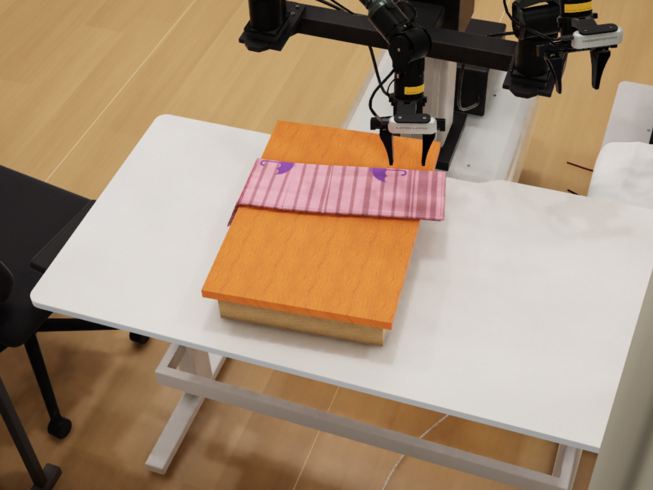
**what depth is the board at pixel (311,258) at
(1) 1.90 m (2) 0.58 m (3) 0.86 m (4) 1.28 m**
1

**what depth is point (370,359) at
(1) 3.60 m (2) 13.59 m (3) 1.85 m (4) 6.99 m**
3

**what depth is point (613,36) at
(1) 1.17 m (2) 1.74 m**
2

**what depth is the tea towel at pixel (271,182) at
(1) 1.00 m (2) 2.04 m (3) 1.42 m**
2

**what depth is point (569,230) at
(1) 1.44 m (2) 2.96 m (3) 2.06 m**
3

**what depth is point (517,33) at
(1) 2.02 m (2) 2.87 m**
1

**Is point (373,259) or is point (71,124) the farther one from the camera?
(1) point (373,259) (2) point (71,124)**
2

